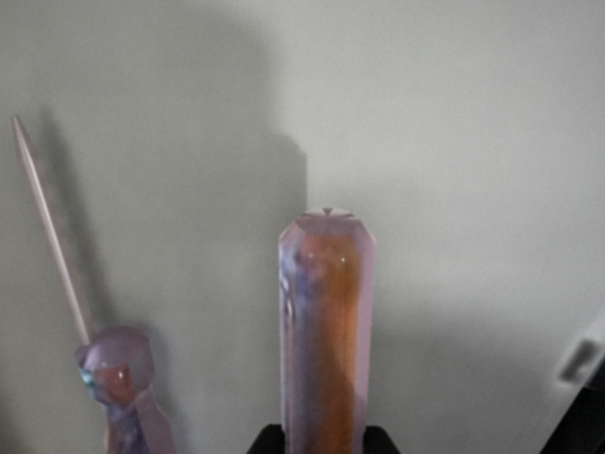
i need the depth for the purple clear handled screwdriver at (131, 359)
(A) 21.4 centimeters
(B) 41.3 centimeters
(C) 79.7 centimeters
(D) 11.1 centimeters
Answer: (D)
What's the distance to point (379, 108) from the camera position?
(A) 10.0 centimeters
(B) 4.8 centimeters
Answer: (A)
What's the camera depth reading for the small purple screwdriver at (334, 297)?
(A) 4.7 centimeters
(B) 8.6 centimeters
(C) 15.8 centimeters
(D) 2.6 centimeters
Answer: (B)
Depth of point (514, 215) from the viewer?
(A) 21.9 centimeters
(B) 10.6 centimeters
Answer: (B)
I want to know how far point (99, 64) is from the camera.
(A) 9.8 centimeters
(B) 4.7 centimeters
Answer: (A)
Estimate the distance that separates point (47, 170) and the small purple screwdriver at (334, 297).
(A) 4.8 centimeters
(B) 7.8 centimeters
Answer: (A)
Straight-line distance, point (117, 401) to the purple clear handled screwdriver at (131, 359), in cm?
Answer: 0.8 centimeters
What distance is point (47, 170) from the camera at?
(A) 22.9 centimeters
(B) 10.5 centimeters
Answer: (B)
